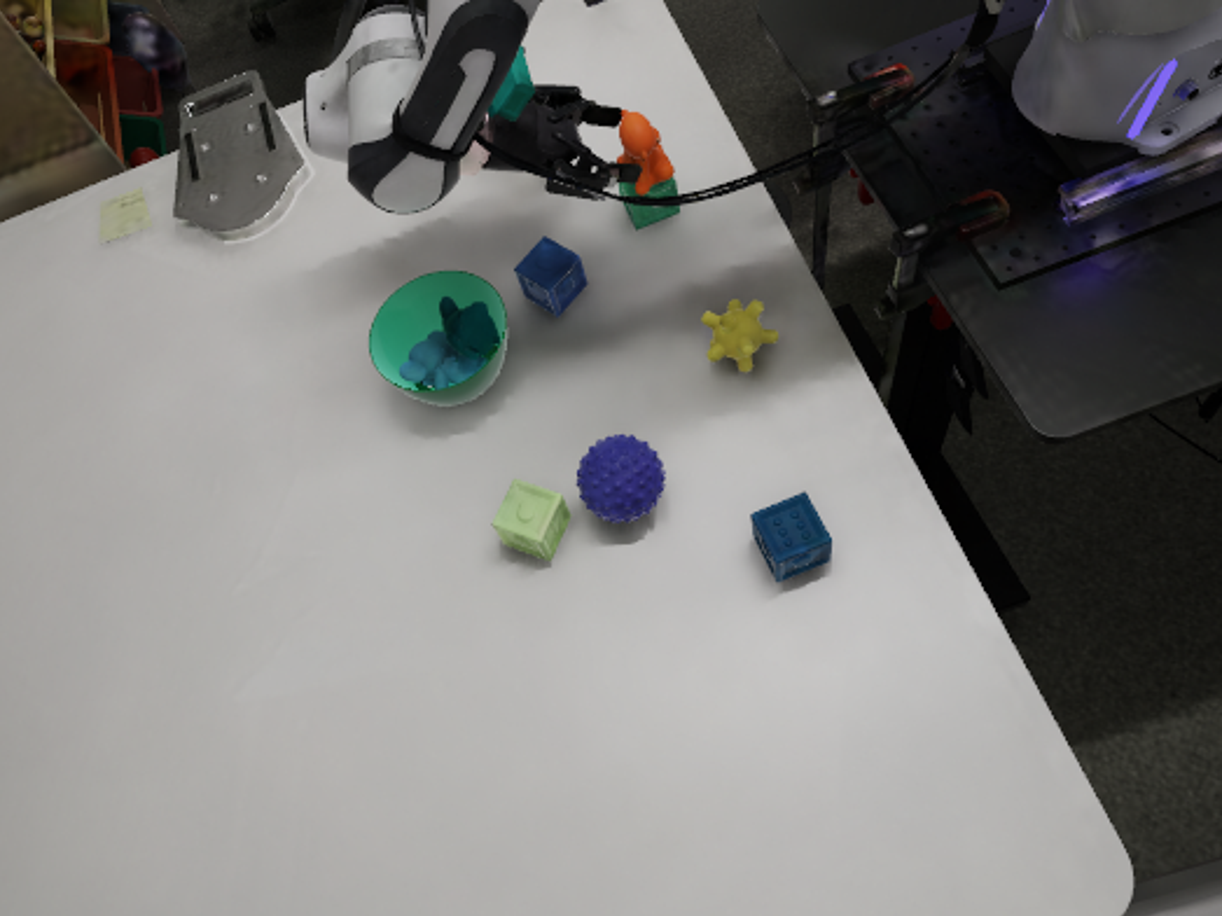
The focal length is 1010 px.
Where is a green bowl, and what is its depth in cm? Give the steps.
Position in the image: (393, 321)
Edges: (369, 338), (506, 338)
Size in the image = 506 - 369 = 137 px
Actual size ≈ 14.9 cm
Depth = focal length · actual size / size in the image = 1010 · 14.9 / 137 = 109.8 cm
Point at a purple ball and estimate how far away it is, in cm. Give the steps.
Position in the image: (608, 470)
Edges: (577, 479), (665, 479)
Size in the image = 665 - 577 = 88 px
Actual size ≈ 8.4 cm
Depth = focal length · actual size / size in the image = 1010 · 8.4 / 88 = 96.4 cm
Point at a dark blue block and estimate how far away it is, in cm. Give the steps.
Position in the image: (795, 550)
Edges: (759, 550), (824, 523)
Size in the image = √((824 - 759)² + (550 - 523)²) = 70 px
Actual size ≈ 6.6 cm
Depth = focal length · actual size / size in the image = 1010 · 6.6 / 70 = 95.2 cm
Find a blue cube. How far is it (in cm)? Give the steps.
Position in the image: (561, 272)
Edges: (530, 299), (573, 252)
Size in the image = √((573 - 530)² + (299 - 252)²) = 64 px
Actual size ≈ 7.4 cm
Depth = focal length · actual size / size in the image = 1010 · 7.4 / 64 = 116.8 cm
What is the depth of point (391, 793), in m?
0.952
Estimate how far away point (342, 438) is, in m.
1.141
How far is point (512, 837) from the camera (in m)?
0.908
